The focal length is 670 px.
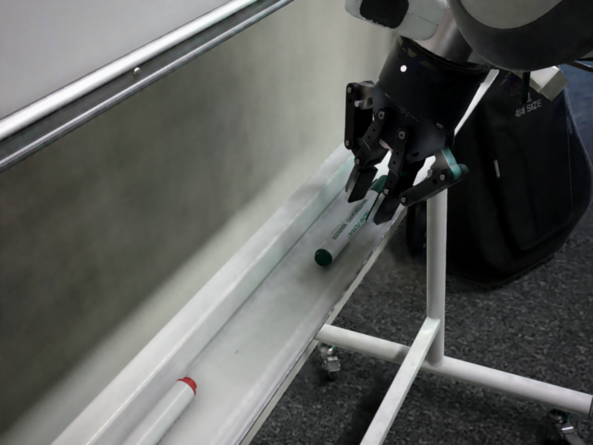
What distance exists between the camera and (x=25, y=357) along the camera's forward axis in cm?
74.1

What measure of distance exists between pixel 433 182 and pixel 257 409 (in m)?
0.222

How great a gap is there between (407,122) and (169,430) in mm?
293

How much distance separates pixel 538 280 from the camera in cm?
156.1

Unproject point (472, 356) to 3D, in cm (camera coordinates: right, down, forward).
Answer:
(36.4, 27.6, 137.7)

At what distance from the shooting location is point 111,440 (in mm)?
420

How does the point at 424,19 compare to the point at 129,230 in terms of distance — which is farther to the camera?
the point at 129,230

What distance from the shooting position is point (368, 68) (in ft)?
4.817

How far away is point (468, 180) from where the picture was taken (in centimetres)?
142.5

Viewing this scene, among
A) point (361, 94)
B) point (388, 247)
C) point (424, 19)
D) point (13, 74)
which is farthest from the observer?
point (388, 247)

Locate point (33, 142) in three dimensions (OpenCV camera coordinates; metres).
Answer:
(-0.121, -0.037, 0.308)

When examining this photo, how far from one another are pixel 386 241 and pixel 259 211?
2.227ft

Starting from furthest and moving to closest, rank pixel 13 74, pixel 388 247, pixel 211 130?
pixel 388 247 > pixel 211 130 > pixel 13 74

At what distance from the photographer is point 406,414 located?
49.84 inches

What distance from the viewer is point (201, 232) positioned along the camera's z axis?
3.291 ft

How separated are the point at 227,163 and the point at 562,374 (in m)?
0.790

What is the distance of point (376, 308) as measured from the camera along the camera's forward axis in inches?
60.49

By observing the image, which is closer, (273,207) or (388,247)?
(273,207)

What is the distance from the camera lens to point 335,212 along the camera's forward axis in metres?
0.647

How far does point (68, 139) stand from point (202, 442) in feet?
1.436

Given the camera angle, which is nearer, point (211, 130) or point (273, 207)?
point (211, 130)

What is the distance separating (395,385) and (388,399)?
0.032 metres

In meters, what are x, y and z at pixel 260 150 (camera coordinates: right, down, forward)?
(-0.061, -0.120, 1.116)
